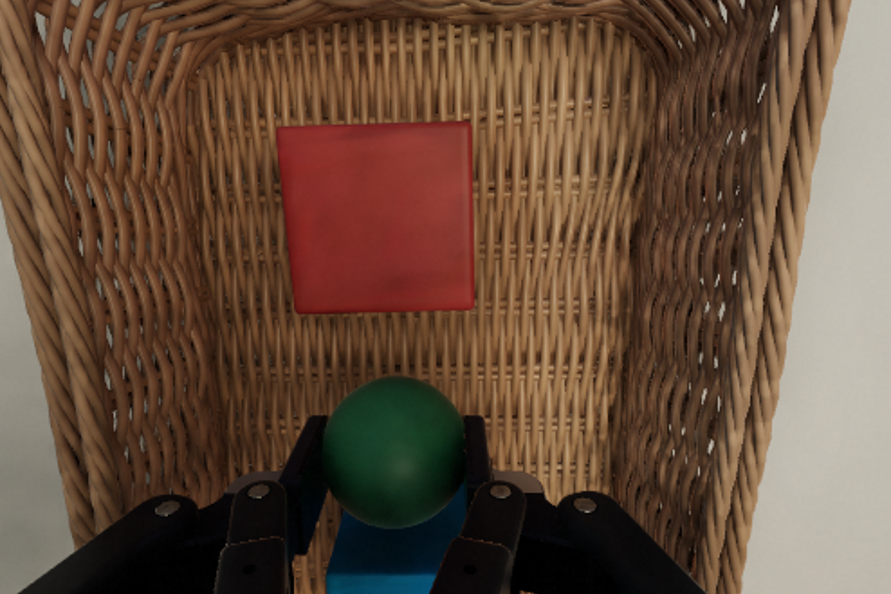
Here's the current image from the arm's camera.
Measured from the camera, the green ball is 15 cm away.
For the red cube seen at <354, 248>, the width is 5 cm.
